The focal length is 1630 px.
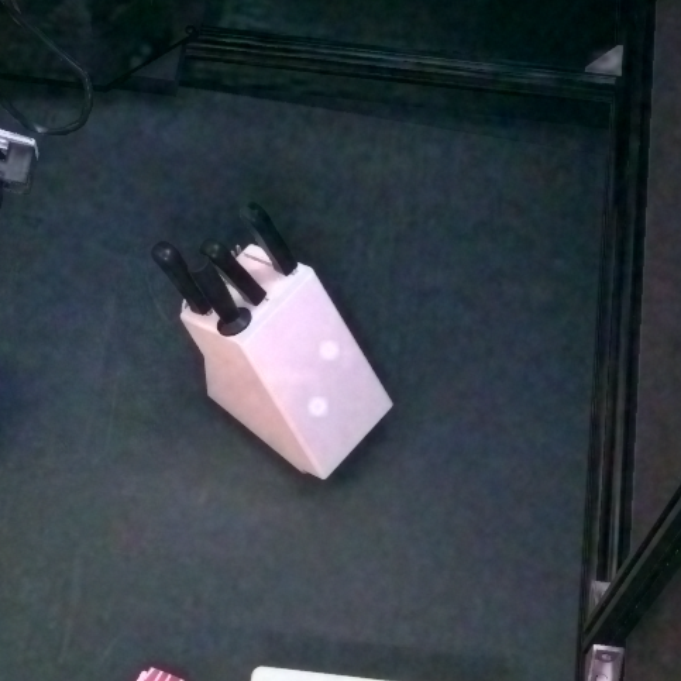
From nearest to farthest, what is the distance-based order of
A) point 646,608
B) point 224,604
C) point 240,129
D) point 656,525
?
point 656,525 → point 646,608 → point 224,604 → point 240,129

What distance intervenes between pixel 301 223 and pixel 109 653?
0.344 m

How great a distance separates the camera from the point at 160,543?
3.579 ft

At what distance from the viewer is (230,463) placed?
1.116 metres

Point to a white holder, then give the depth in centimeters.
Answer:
(285, 363), 103.5 centimeters

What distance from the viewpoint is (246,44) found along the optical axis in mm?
1240

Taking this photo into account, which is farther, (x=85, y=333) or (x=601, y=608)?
(x=85, y=333)

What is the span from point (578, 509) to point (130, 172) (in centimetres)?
41.2

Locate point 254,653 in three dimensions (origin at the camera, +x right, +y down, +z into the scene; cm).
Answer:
(-5.6, 20.5, 106.1)

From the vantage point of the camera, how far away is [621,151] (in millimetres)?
1210

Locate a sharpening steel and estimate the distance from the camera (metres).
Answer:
(205, 278), 0.983 metres

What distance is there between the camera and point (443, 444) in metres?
1.127

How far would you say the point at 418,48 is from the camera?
1.267m

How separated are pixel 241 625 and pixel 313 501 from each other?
99mm

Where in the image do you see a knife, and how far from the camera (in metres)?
[264,236], 1.005 metres

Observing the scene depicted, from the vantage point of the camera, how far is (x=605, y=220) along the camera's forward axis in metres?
1.199

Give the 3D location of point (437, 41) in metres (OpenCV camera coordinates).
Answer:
(0.076, -0.233, 1.270)

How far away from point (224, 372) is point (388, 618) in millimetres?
195

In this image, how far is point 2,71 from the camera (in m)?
1.200
